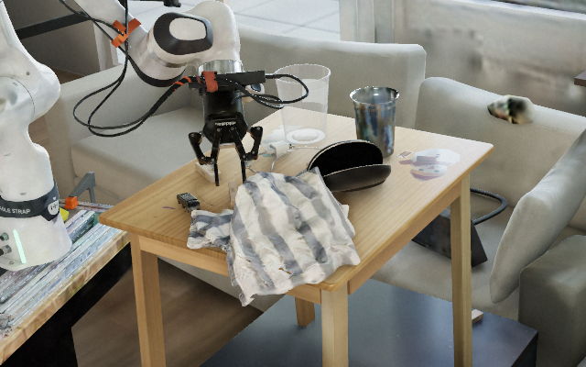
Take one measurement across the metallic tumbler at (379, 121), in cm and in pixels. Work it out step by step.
Real size ≈ 7.8 cm
Edges: (355, 119), (395, 123)
Apparent size = √((395 − 355)² + (123 − 119)²) = 40 px
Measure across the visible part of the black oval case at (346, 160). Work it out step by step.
Real size ≈ 9.3 cm
Edges: (343, 141), (353, 191)
Apparent size = √((353 − 343)² + (191 − 141)²) = 51 px
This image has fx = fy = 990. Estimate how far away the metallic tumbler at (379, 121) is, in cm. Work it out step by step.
Distance from the camera = focal length × real size / apparent size = 990 × 7.8 / 40 = 193.1 cm
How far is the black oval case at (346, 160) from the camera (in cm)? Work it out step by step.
Distance from the camera = focal length × real size / apparent size = 990 × 9.3 / 51 = 180.5 cm
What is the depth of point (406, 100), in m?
3.23
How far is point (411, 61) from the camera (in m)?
3.21
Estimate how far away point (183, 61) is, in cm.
182.7
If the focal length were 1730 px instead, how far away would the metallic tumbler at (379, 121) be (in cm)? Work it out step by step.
Distance from the camera = focal length × real size / apparent size = 1730 × 7.8 / 40 = 337.4 cm
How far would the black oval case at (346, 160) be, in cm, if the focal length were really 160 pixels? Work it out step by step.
Distance from the camera = focal length × real size / apparent size = 160 × 9.3 / 51 = 29.2 cm
